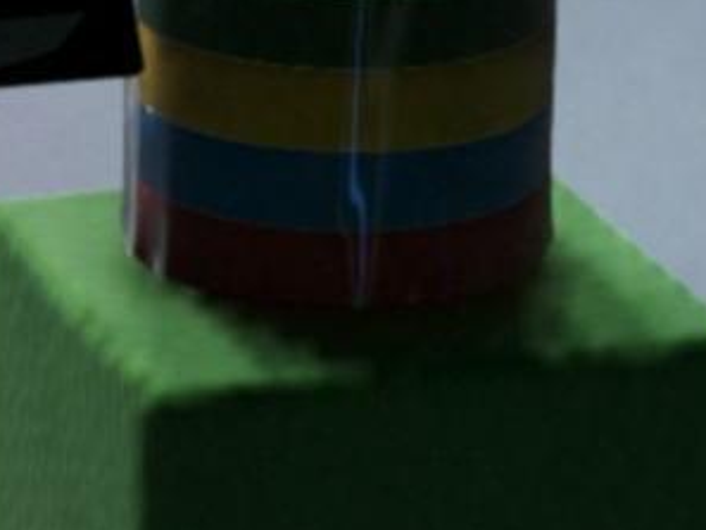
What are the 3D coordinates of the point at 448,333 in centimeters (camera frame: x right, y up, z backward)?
(0.9, -0.7, -54.2)

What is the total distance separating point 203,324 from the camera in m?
0.543

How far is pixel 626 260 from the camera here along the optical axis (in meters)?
0.564

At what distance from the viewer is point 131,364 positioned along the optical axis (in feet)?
1.748

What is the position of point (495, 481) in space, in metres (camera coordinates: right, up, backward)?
(0.014, -0.021, -0.539)

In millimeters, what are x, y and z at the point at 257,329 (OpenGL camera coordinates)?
(-9, -6, -542)

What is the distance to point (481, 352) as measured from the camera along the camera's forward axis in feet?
1.763

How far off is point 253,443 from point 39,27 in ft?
0.301

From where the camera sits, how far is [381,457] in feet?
1.753

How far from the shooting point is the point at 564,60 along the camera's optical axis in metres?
0.830

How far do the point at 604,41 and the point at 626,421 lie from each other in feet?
0.991

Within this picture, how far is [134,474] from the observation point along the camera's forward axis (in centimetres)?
53.2

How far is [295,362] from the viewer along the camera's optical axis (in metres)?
0.534

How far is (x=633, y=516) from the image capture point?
0.546m
